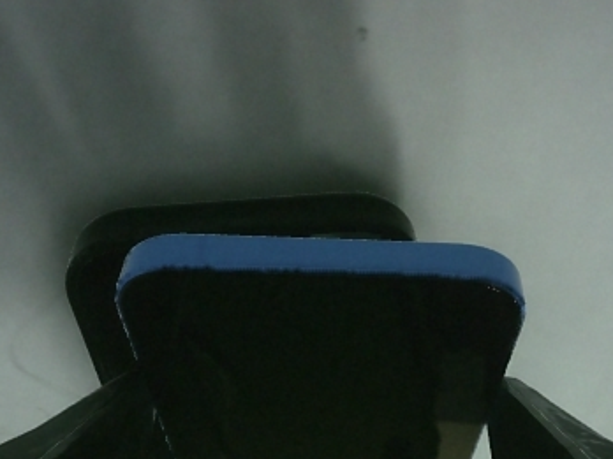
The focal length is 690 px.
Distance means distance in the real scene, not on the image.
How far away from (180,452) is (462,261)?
8.8cm

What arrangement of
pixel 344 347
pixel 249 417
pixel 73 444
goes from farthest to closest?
pixel 249 417, pixel 344 347, pixel 73 444

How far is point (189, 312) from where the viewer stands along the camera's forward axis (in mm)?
120

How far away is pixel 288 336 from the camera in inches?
4.88

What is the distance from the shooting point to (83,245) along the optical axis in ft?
0.464

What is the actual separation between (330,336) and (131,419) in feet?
0.137

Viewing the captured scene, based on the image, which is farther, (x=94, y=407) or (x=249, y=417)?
(x=249, y=417)

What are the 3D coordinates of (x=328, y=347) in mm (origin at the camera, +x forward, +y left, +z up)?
(126, -4, -22)

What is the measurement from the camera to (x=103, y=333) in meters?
0.165

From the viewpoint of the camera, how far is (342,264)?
0.111 meters

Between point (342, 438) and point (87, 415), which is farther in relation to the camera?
point (342, 438)

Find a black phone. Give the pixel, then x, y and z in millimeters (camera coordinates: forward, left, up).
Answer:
(360, 371), at (131, -10, -27)

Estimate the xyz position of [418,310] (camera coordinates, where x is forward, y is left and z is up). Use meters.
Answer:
(0.116, -0.019, -0.014)

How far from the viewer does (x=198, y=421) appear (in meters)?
0.149

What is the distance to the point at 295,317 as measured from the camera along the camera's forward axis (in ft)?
0.392

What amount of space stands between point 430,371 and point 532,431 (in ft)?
0.074

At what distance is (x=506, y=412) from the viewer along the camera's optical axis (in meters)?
0.130

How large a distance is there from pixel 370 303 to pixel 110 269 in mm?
67
